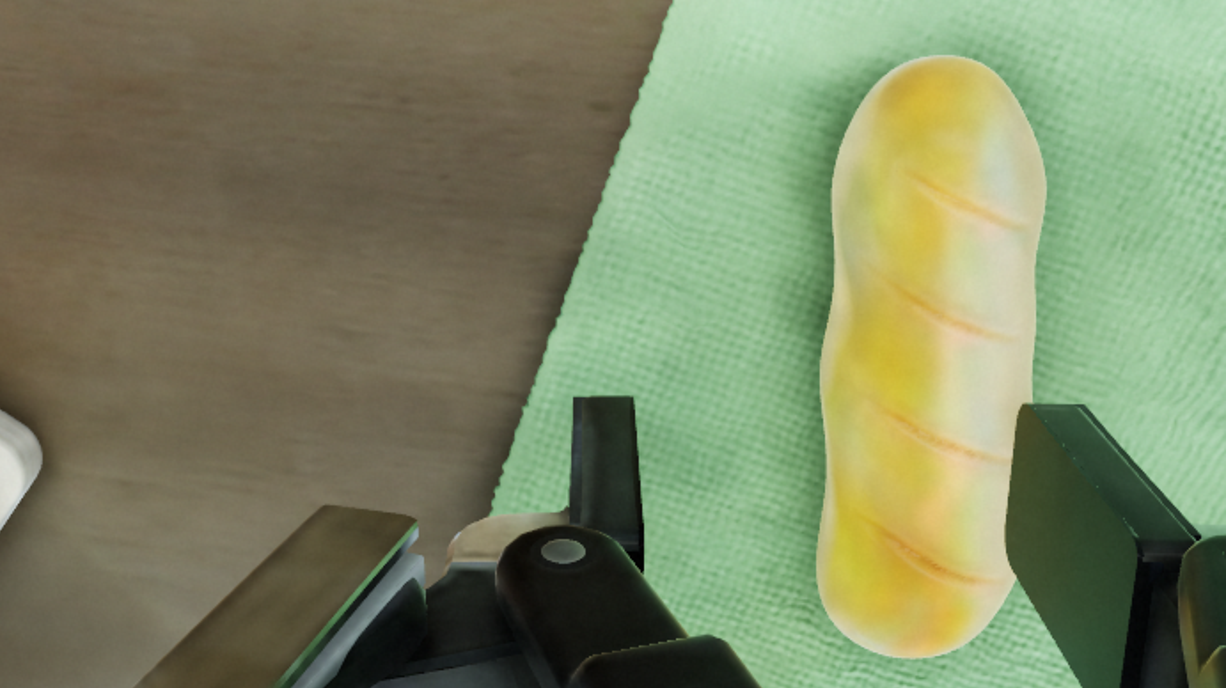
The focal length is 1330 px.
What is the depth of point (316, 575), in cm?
10.9
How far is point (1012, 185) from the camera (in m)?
0.186
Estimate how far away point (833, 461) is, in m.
0.215
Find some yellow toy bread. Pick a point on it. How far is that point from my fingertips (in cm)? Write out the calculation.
Where the fingertips would meet: at (815, 458), depth ≈ 16.8 cm
Yellow toy bread: at (909, 447), depth ≈ 20.0 cm
Ahead = object depth − fingertip depth = 20.0 − 16.8 = 3.2 cm
Right of the fingertips ≈ 2.1 cm
Down from the fingertips ≈ 0.2 cm
Distance = √(ahead² + right² + down²) = √(3.2² + 2.1² + 0.2²) = 3.8 cm
